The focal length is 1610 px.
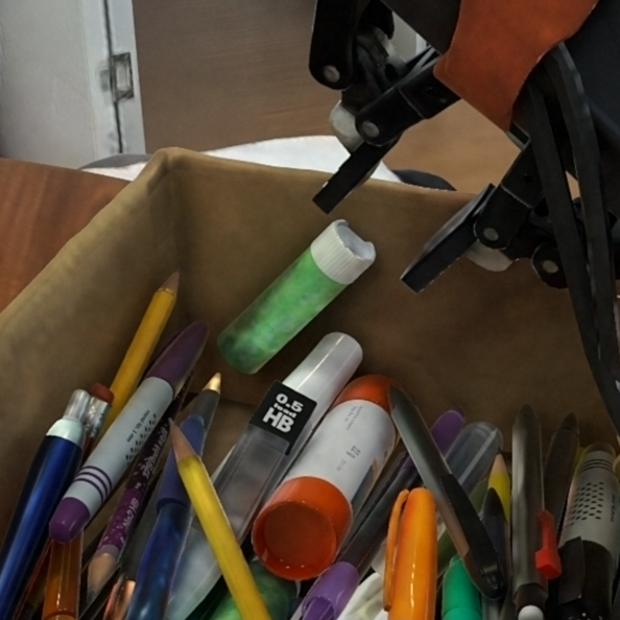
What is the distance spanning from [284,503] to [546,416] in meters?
0.12

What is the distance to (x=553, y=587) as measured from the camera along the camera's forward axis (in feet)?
1.38

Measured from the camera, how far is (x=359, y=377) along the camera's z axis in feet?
1.84

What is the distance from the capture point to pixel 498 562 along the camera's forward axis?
42.9 centimetres

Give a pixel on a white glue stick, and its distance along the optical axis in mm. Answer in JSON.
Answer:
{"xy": [361, 445], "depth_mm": 504}

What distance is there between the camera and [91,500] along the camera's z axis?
454 mm

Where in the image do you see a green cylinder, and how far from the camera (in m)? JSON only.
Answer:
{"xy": [313, 273], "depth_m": 0.529}

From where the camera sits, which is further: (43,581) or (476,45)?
(43,581)

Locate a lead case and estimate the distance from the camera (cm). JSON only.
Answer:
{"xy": [247, 473], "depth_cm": 47.3}

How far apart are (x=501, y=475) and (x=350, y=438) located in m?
0.05

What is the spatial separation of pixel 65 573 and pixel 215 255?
0.14 metres

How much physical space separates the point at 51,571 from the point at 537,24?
246 mm

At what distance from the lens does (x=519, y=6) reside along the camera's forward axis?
0.923 ft

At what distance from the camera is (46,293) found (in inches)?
18.82

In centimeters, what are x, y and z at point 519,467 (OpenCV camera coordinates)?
(6.3, 4.7, 48.0)

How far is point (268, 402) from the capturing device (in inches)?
19.70

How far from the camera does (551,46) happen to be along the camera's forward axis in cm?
28.3

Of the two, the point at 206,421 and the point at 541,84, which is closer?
the point at 541,84

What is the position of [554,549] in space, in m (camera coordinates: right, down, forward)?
(0.065, 0.064, 0.425)

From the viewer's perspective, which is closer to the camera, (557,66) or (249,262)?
(557,66)
